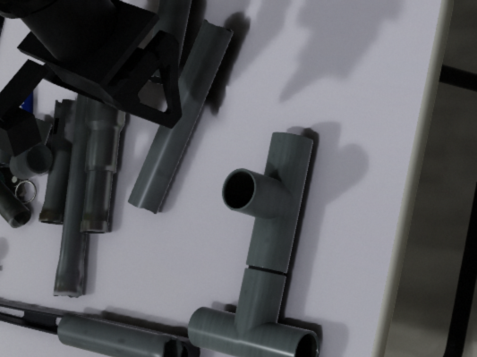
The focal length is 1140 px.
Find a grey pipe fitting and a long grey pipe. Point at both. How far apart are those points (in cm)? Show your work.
Grey pipe fitting: at (275, 212), depth ≈ 84.0 cm
Long grey pipe: at (157, 162), depth ≈ 94.2 cm
Offset across the image ≈ 9.7 cm
Depth offset = 94.2 − 84.0 = 10.2 cm
Distance = √(offset across the image² + depth offset²) = √(9.7² + 10.2²) = 14.1 cm
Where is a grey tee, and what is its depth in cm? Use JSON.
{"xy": [257, 323], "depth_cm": 83.9}
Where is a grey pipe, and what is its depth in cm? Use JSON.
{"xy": [89, 340], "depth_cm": 93.3}
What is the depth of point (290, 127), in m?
0.89
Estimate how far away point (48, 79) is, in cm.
86.2
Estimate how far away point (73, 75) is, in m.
0.81
